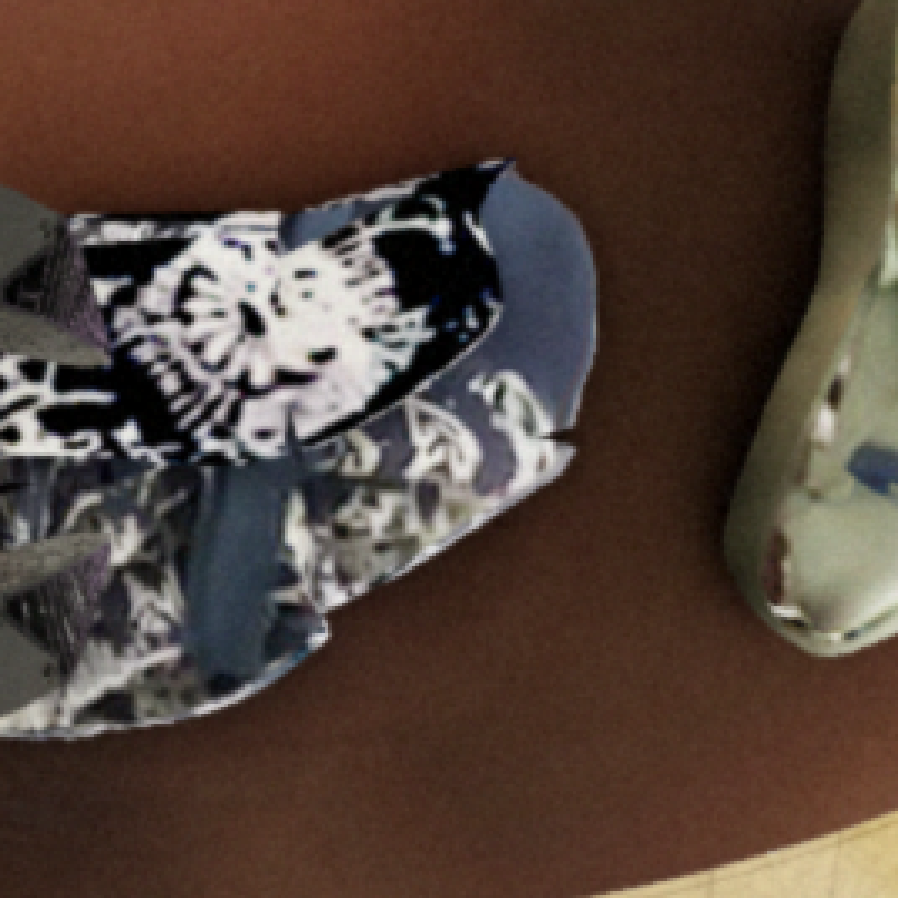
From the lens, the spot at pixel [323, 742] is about 9.9in away.
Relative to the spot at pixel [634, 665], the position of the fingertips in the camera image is higher.
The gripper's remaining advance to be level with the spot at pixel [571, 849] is 2.4in.
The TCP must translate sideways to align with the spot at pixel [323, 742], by 2.2in to the right.
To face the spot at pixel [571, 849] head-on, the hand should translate 5.8in to the right and 5.9in down.
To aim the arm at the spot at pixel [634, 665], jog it 6.5in to the right and 3.0in down.
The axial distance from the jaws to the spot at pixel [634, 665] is 2.5in.
